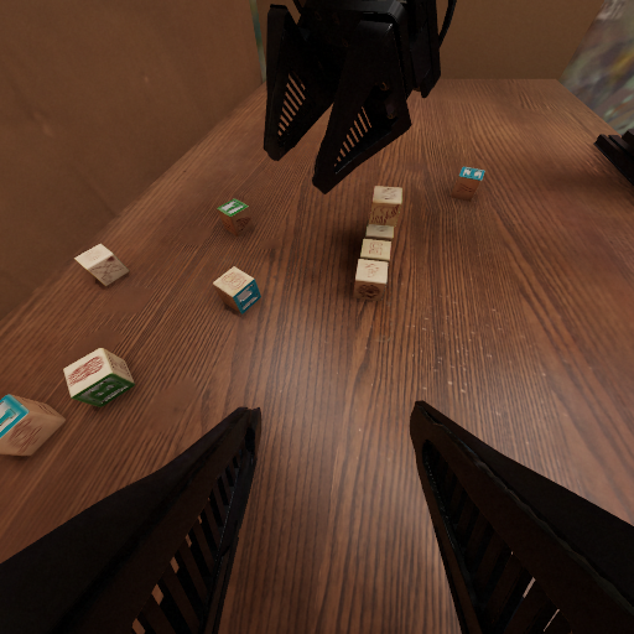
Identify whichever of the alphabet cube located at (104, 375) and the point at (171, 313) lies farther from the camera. The point at (171, 313).
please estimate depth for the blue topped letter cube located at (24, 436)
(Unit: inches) 6.9 in.
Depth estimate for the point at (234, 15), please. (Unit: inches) 22.1 in.
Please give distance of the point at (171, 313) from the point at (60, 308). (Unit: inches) 5.1 in.
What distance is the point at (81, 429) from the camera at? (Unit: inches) 7.6 in.
